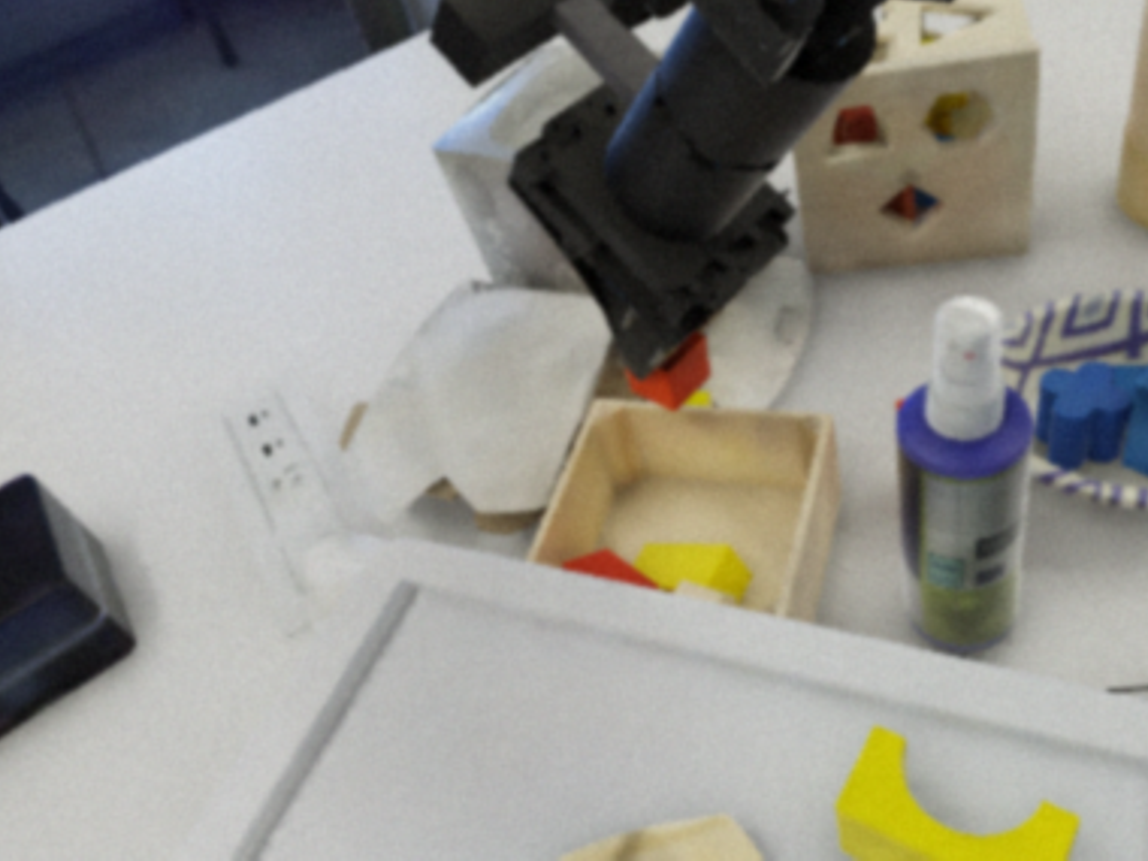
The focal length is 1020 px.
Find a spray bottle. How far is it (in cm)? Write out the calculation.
Location: (944, 481)
Endpoints: (900, 512), (1026, 512)
Size in pixels = 1026 − 900 = 126 px
Real size ≈ 4.9 cm
Depth = focal length × real size / size in pixels = 1020 × 4.9 / 126 = 39.7 cm
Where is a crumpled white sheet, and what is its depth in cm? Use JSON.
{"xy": [490, 361], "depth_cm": 57.0}
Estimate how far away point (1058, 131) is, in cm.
72.7
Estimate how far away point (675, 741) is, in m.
0.360
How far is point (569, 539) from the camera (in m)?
0.534
